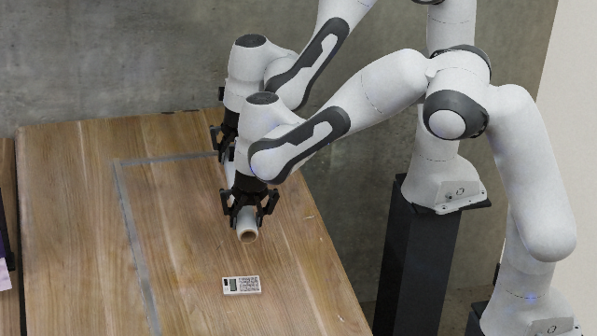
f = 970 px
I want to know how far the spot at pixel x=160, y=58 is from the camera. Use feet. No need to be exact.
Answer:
approximately 9 feet
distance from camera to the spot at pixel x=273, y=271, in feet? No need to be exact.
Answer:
approximately 7 feet
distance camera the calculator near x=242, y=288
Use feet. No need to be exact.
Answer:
approximately 7 feet
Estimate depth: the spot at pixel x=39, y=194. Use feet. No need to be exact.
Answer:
approximately 8 feet
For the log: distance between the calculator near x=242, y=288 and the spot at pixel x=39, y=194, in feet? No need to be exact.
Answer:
approximately 2 feet
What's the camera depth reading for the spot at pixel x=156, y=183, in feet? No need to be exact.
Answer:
approximately 8 feet
